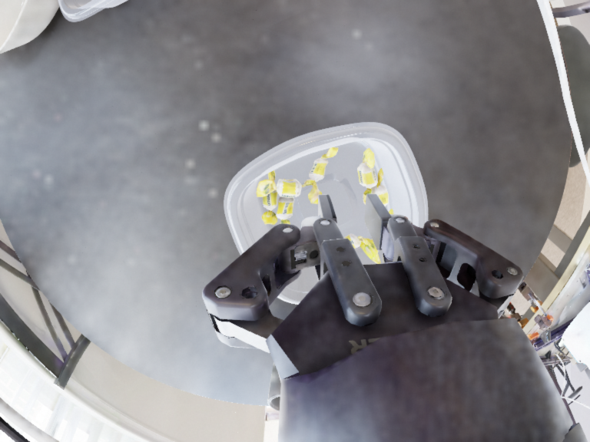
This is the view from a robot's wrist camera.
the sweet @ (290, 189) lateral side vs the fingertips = left
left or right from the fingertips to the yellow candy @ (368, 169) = right
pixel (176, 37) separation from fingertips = 8.8 inches
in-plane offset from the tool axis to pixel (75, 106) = 11.9 inches to the left / 3.8 inches up
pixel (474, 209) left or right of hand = right
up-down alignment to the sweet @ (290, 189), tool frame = 0.6 inches down
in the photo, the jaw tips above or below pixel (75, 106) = below
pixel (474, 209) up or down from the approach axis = down
